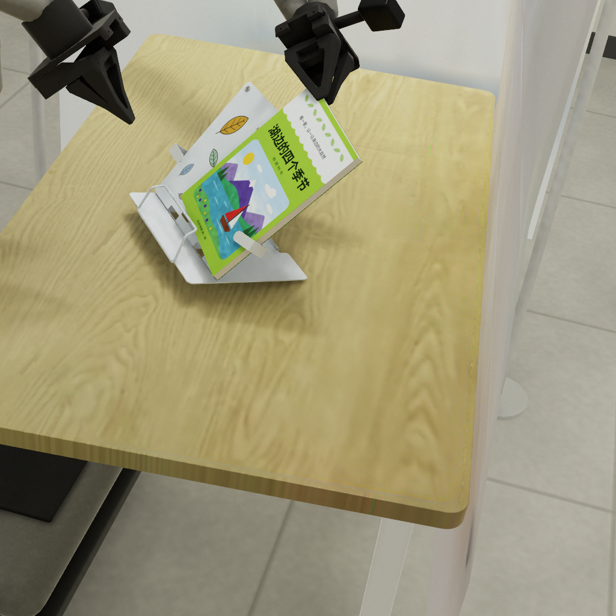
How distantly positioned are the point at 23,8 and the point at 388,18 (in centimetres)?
42.7

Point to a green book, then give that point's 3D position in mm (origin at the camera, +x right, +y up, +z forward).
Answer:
(308, 147), at (0, 182, 1216)

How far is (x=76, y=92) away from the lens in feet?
3.63

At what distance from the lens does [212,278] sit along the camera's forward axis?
1.25 meters

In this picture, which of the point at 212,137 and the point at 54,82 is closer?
the point at 54,82

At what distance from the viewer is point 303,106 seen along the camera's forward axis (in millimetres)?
1251

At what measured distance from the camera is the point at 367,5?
1256mm

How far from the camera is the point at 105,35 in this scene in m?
1.07

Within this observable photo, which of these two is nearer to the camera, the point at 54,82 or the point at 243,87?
the point at 54,82

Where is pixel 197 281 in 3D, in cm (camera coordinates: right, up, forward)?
(-12.7, 3.1, 123.6)

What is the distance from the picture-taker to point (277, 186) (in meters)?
1.22

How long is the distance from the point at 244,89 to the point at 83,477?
73.6cm

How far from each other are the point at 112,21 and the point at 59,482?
2.850 feet

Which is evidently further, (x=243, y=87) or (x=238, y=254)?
(x=243, y=87)

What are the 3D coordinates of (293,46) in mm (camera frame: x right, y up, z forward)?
(-17, 312, 1277)

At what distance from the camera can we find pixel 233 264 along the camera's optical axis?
121.5 centimetres

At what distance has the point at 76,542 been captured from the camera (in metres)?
1.68

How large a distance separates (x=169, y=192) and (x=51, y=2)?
300 mm
